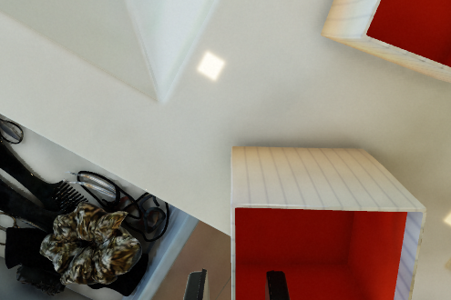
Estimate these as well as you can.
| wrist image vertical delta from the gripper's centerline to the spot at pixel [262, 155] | Up 0.035 m |
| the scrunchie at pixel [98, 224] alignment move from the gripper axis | Left 0.156 m, down 0.107 m |
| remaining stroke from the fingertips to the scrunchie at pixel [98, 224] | 0.314 m |
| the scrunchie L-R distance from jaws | Left 0.156 m |
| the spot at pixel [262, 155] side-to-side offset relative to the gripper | Right 0.013 m |
